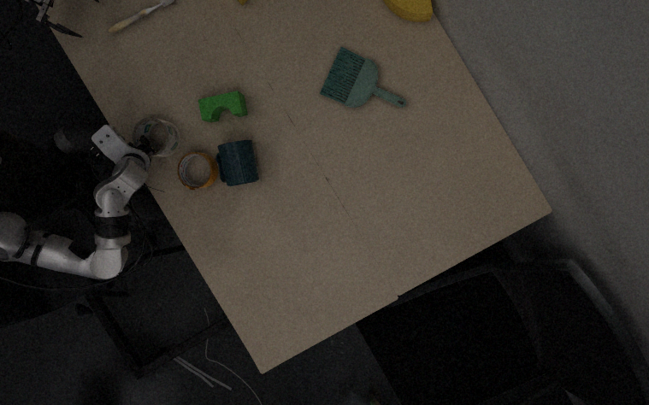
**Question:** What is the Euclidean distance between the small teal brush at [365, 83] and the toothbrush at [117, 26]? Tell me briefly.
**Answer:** Approximately 24.7 inches.

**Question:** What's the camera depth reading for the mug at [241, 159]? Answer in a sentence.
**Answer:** The camera is 34.8 inches from the mug at [241, 159].

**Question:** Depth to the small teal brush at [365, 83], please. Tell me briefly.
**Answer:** Depth: 35.5 inches.

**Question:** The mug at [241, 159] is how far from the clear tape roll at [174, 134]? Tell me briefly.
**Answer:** Approximately 7.8 inches.

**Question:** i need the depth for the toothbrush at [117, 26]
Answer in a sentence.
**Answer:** That's 37.8 inches.

